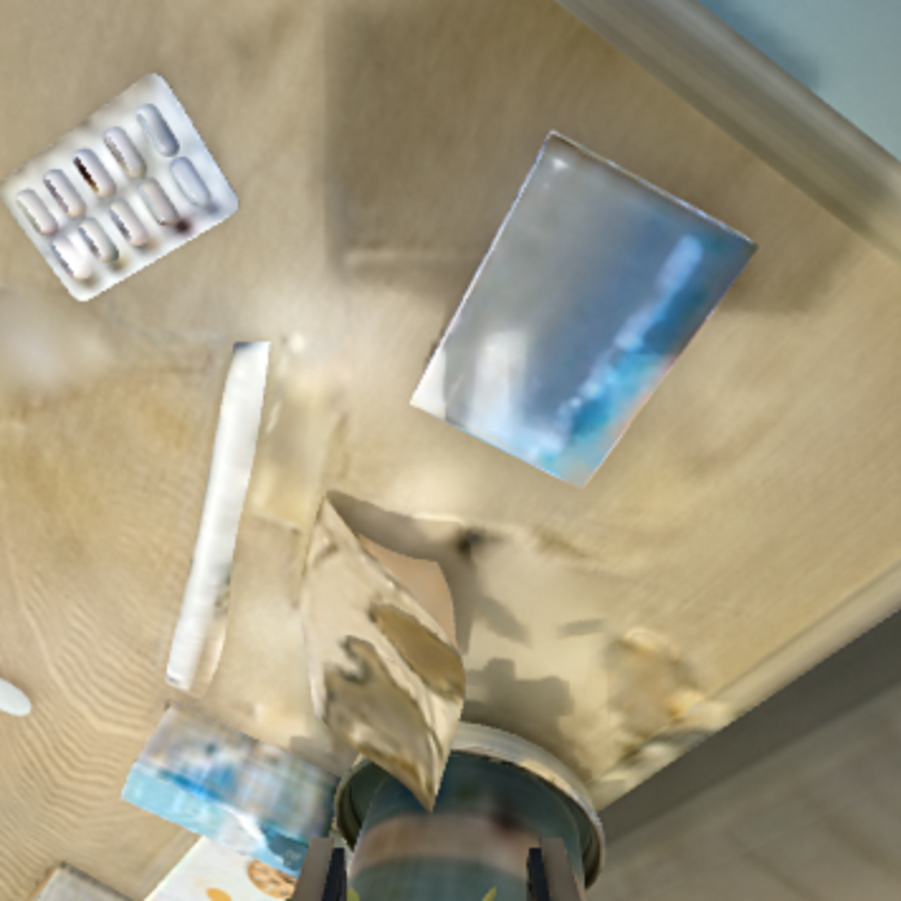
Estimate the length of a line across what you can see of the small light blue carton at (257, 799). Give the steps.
Physical size ≈ 11.5 cm
Edges: (142, 747), (328, 832)
Apparent size = √((328 - 142)² + (832 - 747)²) = 205 px
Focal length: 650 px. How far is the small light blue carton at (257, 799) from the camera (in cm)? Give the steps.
Depth = focal length × physical size / apparent size = 650 × 11.5 / 205 = 36.5 cm
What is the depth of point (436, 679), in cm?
28.7
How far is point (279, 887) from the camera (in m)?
0.459
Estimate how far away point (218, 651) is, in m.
0.360
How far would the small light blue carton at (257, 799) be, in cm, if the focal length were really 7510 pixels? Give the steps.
Depth = focal length × physical size / apparent size = 7510 × 11.5 / 205 = 421.3 cm
